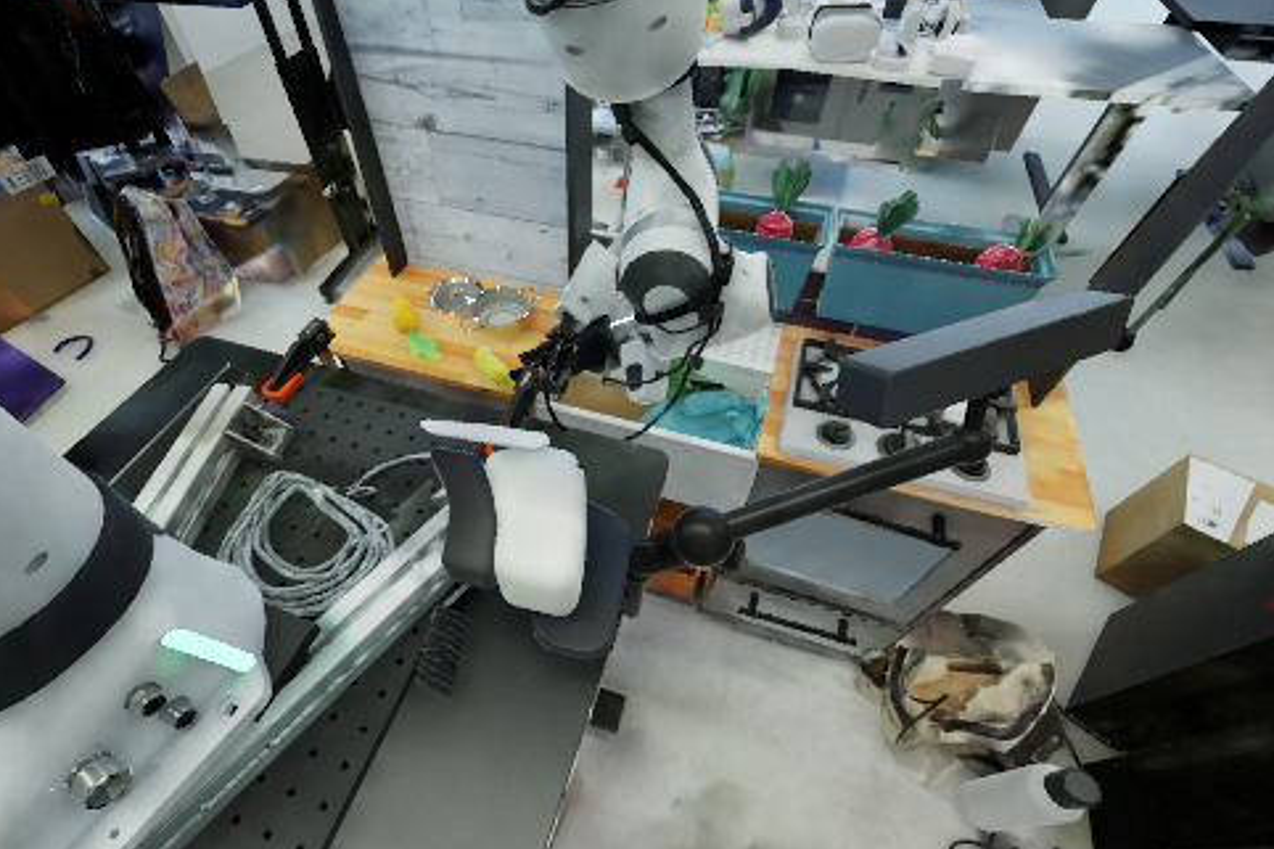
Prompt: Does the rucksack measure less than 20 cm from side to side? Reply YES or NO.
Response: NO

Prompt: Which sits further from the lens, the white rounded block or the toy radish at <783, 186>?
Response: The toy radish, by depth.

Prompt: Camera-to-rucksack range in centimeters?
Response: Estimated at 166.8 cm.

Prompt: In this image, which is closer: the bag at <979, 678> or the flask?
Response: The closer one is the flask.

Prompt: How far does the bag at <979, 678> sit from the toy radish at <783, 186> in centimeters?
Response: Best guess: 89.7 cm.

Prompt: Roughly how far is the rucksack at <181, 289> from the flask at <1058, 794> in the actual scene in centimeters?
Response: Approximately 232.2 cm.

